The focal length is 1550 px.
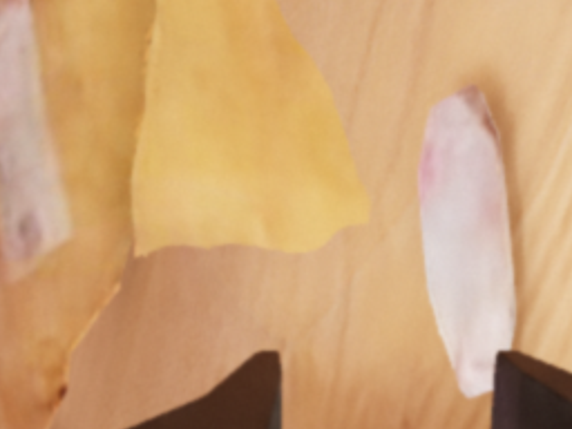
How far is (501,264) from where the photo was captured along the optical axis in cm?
25.5

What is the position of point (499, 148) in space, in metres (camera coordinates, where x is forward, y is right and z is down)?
(0.263, 0.036, -0.011)

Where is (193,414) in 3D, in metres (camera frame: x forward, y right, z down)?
(0.142, -0.008, 0.018)

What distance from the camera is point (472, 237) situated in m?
0.26

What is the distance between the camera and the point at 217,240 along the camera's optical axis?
1.172 feet

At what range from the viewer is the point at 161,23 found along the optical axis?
1.282 feet

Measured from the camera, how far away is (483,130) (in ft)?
0.86

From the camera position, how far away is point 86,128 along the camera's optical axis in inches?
15.18

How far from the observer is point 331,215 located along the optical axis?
31.2cm

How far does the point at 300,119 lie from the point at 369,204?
0.109 feet

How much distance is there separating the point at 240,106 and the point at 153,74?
0.175ft

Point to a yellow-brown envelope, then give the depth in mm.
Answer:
(144, 21), 396 mm

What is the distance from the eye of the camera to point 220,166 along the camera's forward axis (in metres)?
0.35

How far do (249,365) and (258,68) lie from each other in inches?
6.98
